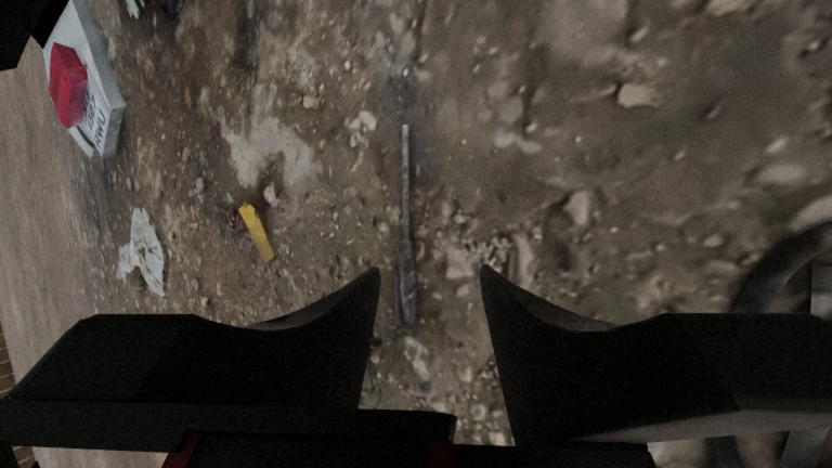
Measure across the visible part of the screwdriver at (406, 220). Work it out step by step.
Real span ≈ 24.8 cm
Endpoints: (406, 124), (406, 330)
Span in pixels = 330 - 124 = 206 px
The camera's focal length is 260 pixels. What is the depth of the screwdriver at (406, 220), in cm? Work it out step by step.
Distance = focal length · real span / span in pixels = 260 · 24.8 / 206 = 31.3 cm
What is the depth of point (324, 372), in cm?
8.3
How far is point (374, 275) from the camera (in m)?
0.140
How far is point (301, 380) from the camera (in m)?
0.070
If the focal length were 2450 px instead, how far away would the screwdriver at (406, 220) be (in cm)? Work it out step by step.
Distance = focal length · real span / span in pixels = 2450 · 24.8 / 206 = 295.0 cm
